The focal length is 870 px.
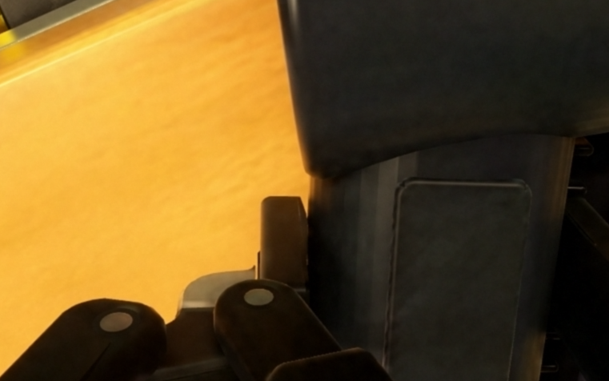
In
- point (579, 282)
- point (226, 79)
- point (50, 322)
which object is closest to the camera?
point (579, 282)

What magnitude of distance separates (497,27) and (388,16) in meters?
0.014

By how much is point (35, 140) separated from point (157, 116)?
30 millimetres

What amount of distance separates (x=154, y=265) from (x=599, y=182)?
11.6 cm

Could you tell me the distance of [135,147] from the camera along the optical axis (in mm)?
214

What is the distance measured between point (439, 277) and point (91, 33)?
109 mm

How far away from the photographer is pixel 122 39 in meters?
0.203

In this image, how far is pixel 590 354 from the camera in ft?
0.463

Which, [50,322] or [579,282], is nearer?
[579,282]

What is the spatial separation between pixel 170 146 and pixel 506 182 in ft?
0.341

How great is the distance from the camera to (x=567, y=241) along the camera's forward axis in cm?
15.1

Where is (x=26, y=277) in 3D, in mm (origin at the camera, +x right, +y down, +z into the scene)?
(-73, 23, 228)

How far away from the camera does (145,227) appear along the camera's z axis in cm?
22.3

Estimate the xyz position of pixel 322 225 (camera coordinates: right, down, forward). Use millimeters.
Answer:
(3, 6, 145)

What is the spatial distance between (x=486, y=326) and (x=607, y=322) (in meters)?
0.019

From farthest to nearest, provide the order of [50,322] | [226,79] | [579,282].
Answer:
[50,322], [226,79], [579,282]

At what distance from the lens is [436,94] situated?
0.119 meters

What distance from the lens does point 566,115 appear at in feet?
0.416

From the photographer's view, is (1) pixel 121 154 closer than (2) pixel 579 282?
No

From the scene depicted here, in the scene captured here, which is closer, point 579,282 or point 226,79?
point 579,282

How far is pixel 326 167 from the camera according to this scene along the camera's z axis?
13.1 cm

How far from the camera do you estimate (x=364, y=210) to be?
13.7 centimetres

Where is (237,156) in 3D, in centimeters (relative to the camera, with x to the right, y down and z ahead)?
(-1.7, -0.8, 21.5)
